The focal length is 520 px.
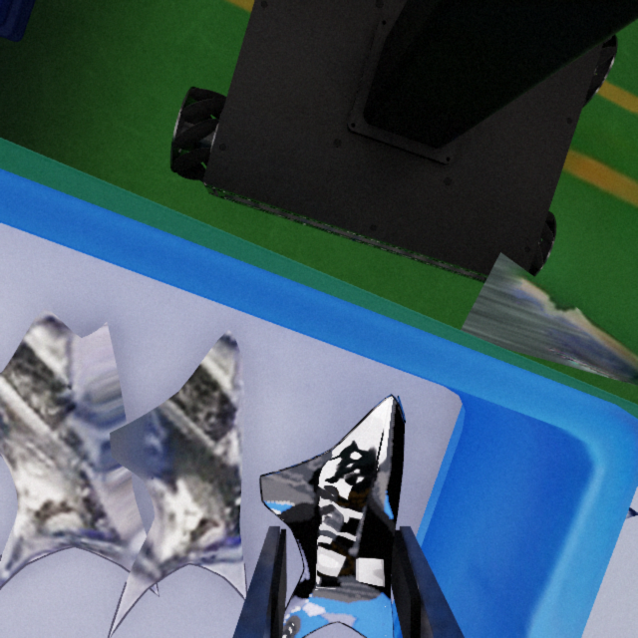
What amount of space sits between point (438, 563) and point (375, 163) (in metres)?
0.692

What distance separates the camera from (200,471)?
0.190 m

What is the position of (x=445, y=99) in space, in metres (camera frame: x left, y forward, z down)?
(-0.152, 0.629, -0.265)

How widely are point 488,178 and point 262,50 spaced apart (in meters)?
0.405

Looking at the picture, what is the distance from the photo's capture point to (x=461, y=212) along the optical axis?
2.760 ft

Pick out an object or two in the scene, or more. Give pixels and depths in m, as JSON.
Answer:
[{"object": "blue tray", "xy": [532, 447], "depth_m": 0.186}]

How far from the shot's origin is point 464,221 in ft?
2.766

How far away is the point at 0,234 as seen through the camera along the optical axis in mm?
202

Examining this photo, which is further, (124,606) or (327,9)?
(327,9)

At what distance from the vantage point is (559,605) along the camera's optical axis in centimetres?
15.6

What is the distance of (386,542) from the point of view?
0.182 metres

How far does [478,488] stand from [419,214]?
0.674 metres

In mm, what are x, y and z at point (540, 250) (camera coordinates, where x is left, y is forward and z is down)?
(-413, 970, -127)

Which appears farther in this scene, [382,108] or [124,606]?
[382,108]

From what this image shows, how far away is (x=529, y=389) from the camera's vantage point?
150 mm

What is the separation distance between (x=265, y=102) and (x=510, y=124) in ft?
1.287

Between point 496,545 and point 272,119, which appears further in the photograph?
point 272,119

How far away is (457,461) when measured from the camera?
23.0cm
